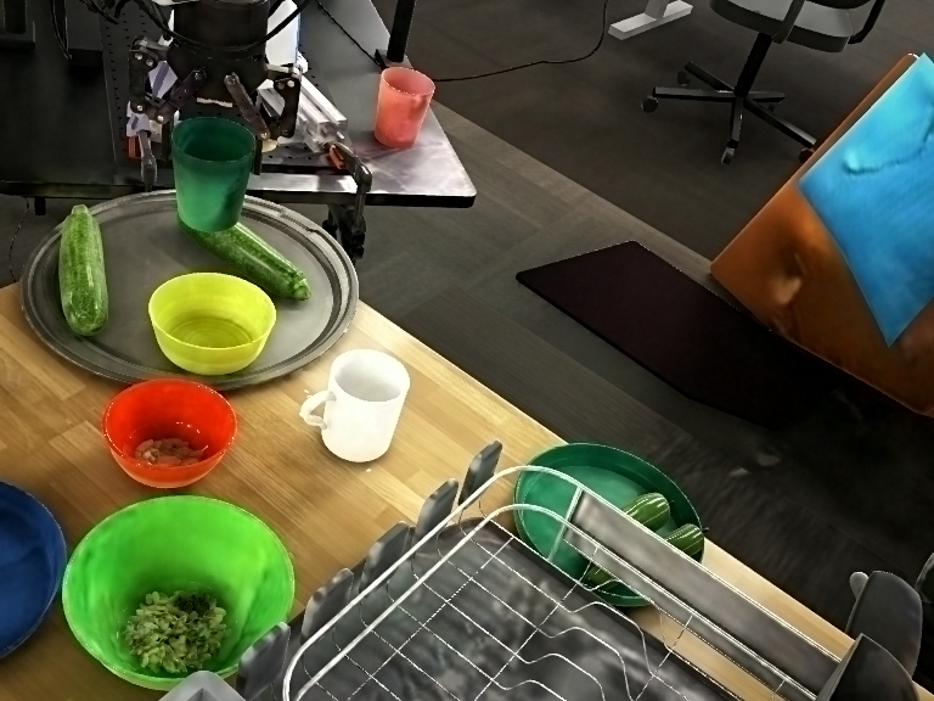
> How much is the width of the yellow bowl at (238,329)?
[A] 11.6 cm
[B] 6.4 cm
A
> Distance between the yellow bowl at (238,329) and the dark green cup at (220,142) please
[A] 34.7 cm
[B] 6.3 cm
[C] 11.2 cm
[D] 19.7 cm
D
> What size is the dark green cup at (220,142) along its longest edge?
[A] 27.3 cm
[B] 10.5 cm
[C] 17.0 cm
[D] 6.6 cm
B
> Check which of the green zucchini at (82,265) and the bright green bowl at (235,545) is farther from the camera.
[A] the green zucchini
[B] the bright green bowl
A
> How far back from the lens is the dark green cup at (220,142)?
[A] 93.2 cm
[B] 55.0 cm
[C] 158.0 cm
A
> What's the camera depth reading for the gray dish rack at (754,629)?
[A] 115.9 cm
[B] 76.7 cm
B
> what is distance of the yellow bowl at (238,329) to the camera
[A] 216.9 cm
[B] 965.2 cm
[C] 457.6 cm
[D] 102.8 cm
D
